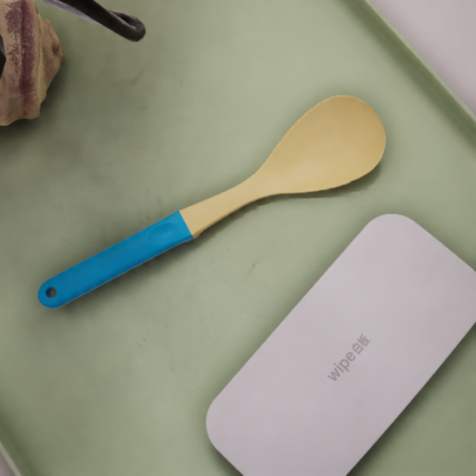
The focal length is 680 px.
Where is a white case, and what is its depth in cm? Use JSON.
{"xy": [402, 302], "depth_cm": 28.6}
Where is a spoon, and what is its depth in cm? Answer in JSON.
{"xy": [345, 127], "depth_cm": 32.3}
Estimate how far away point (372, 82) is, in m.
0.332
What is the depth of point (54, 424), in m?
0.321
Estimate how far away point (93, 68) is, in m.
0.350
